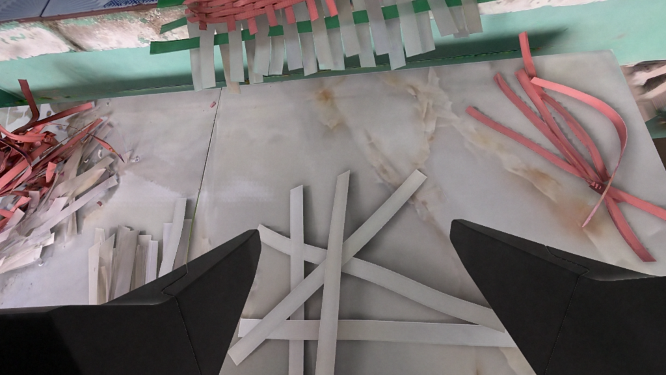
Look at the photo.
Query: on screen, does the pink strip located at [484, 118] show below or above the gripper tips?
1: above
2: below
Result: 1
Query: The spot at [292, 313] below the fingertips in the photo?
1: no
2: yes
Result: 2
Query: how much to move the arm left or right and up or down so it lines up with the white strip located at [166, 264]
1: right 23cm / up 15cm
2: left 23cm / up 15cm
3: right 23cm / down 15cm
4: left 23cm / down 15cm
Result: 4
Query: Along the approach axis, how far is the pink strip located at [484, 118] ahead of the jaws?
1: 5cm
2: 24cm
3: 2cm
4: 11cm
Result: 2
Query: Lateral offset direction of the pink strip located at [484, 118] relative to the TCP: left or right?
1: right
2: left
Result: 1
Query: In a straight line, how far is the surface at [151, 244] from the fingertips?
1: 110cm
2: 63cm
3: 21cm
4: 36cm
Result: 4
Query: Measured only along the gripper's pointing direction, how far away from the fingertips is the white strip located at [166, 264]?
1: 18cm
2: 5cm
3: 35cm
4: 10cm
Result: 1
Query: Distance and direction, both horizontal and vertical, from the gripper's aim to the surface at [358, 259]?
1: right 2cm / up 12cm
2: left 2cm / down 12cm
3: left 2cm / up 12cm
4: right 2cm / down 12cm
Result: 4
